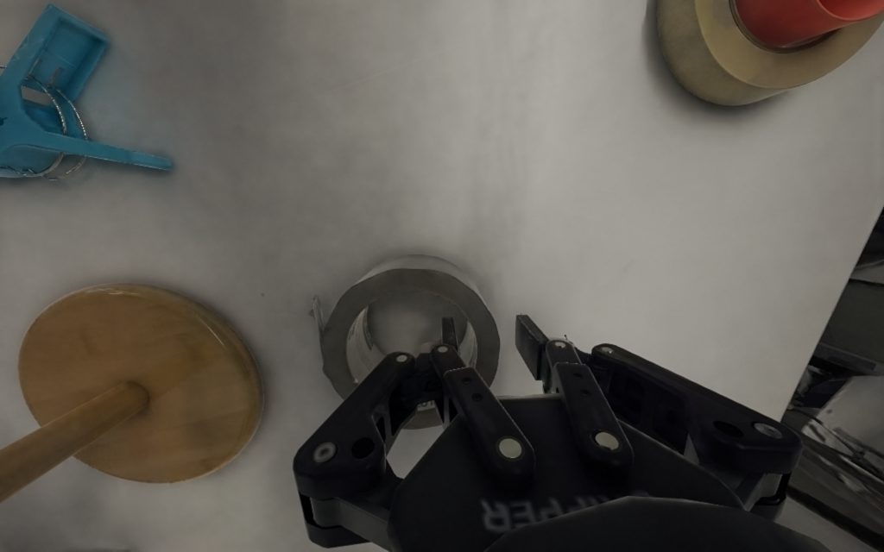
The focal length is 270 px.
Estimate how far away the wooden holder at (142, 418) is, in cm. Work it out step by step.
True size ≈ 16.3 cm
Opposite edges: (23, 396), (258, 369)
Size in pixels = sqrt((258 - 23)^2 + (396 - 369)^2) = 237 px
Depth = focal length * true size / size in pixels = 270 * 16.3 / 237 = 18.6 cm
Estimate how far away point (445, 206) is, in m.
0.184
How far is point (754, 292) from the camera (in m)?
0.205
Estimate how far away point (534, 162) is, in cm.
18.0
